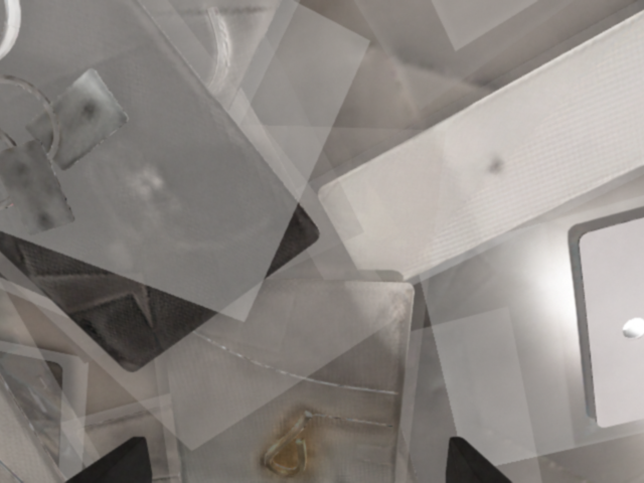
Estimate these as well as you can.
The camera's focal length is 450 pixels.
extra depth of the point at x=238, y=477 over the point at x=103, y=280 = 1 in.
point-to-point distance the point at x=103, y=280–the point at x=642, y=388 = 5 in.
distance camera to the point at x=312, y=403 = 4 in.
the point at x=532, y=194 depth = 4 in.
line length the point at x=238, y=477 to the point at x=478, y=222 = 4 in.
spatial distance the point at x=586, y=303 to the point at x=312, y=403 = 3 in.
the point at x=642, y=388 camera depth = 4 in.
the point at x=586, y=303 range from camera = 4 in.
